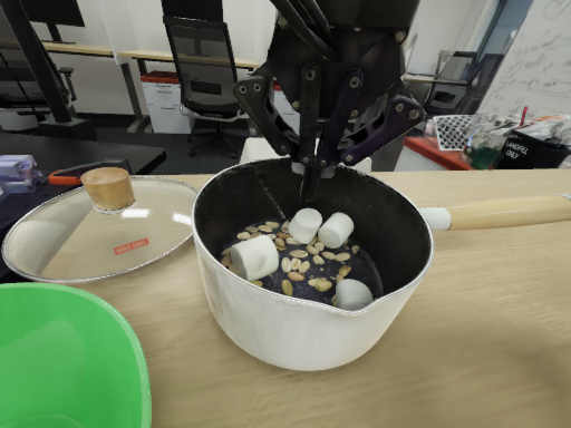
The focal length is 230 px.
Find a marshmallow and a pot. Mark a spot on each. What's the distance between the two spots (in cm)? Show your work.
Marshmallow: at (303, 229), depth ≈ 22.3 cm
Pot: at (397, 232), depth ≈ 19.3 cm
Difference across the image ≈ 7.7 cm
Depth difference = 22.3 − 19.3 = 3.0 cm
Total distance = √(difference across the image² + depth difference²) = √(7.7² + 3.0²) = 8.3 cm
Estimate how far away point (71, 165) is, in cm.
39.8
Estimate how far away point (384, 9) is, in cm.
10.1
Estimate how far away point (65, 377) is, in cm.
11.8
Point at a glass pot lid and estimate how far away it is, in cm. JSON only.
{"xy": [70, 237], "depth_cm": 19.3}
